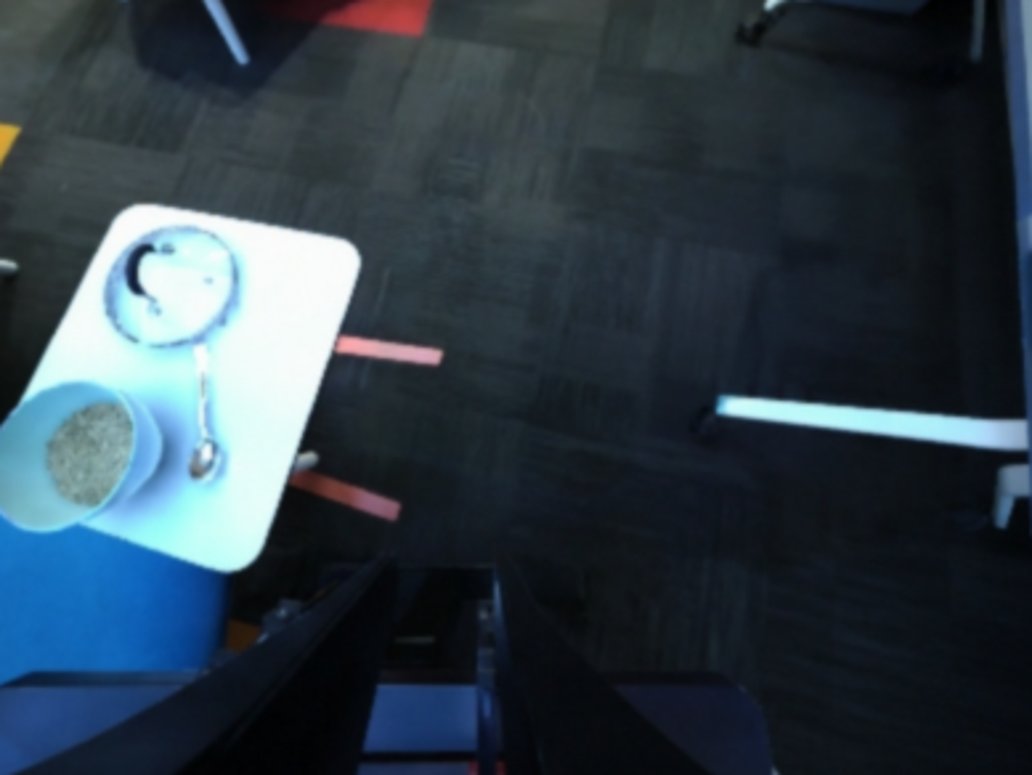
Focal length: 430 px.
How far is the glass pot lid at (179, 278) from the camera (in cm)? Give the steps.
Physical span ≈ 16.8 cm
Opposite edges: (122, 336), (219, 239)
Span in the image = √((219 - 122)² + (336 - 239)²) = 137 px
Distance from the camera = focal length × physical span / span in the image = 430 × 16.8 / 137 = 52.7 cm
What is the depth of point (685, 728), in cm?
31.2
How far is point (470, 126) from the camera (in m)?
1.357
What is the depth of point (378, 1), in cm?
149.8
